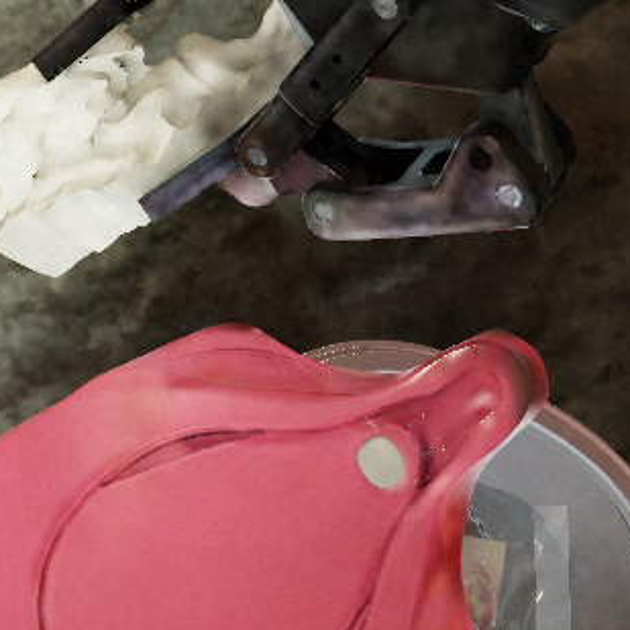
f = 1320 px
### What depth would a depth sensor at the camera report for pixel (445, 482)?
Around 35.4 centimetres.

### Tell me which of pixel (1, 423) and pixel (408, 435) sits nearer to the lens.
The closer one is pixel (408, 435).

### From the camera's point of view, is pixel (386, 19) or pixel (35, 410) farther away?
Looks like pixel (35, 410).

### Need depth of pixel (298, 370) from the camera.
Close to 37.1 centimetres.

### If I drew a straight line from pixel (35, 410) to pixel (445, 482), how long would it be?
approx 17.5 centimetres

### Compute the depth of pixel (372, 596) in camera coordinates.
35.4 centimetres or so.

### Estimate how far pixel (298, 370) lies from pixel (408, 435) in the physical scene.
It comes to 3.7 centimetres.

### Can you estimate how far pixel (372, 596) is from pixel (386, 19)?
Around 16.2 centimetres.

